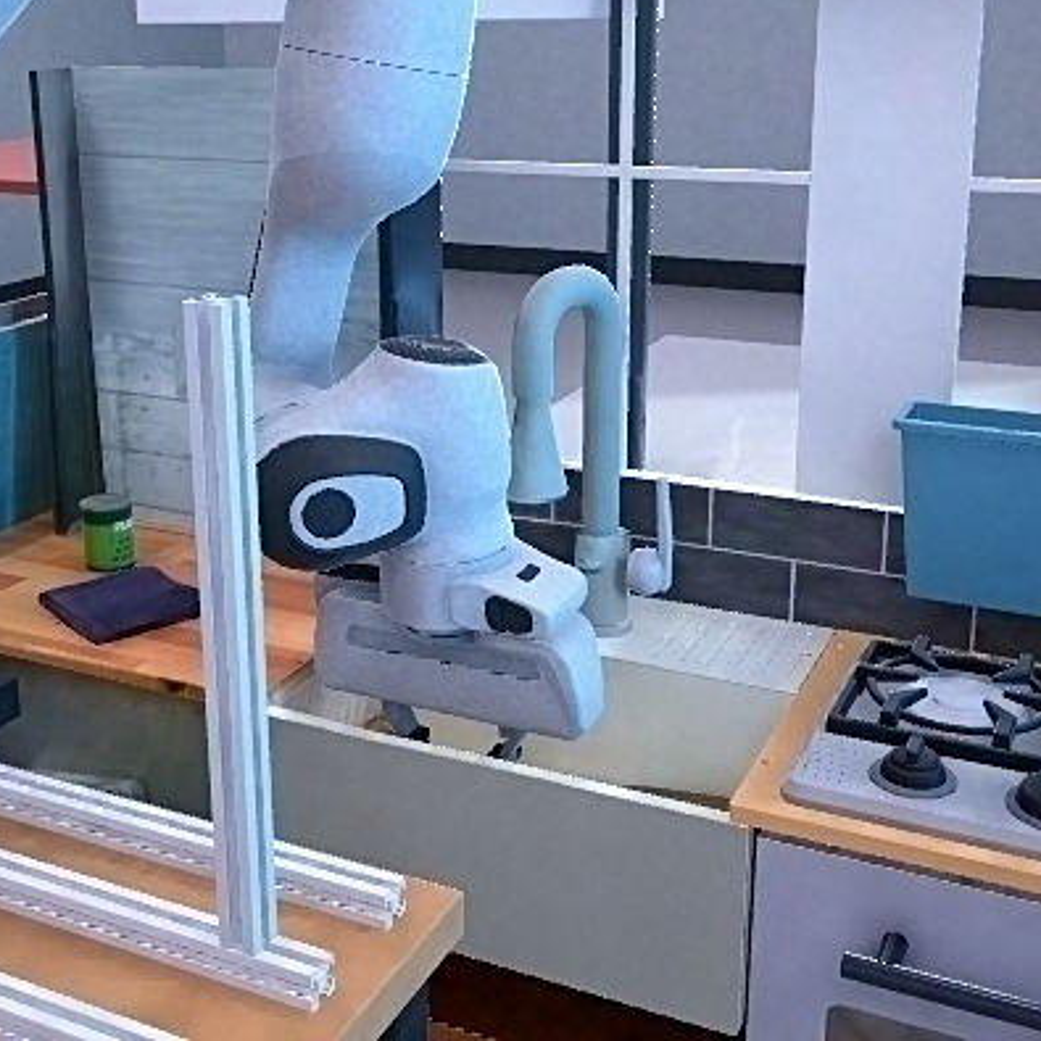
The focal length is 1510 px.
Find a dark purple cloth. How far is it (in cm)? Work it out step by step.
Pixel: (104, 623)
Endpoints: (61, 620), (192, 587)
Apparent span = sqrt((192 - 61)**2 + (620 - 587)**2) = 135 px
Physical span ~ 10.4 cm
Distance = focal length * physical span / apparent span = 1510 * 10.4 / 135 = 116.3 cm
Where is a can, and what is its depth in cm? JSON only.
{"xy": [104, 509], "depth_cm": 122.9}
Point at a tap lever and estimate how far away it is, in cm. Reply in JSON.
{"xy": [647, 573], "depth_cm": 107.7}
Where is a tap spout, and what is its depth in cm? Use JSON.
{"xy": [604, 386], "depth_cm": 106.2}
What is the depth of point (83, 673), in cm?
110.6
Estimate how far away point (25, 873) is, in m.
0.777
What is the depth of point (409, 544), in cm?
93.6
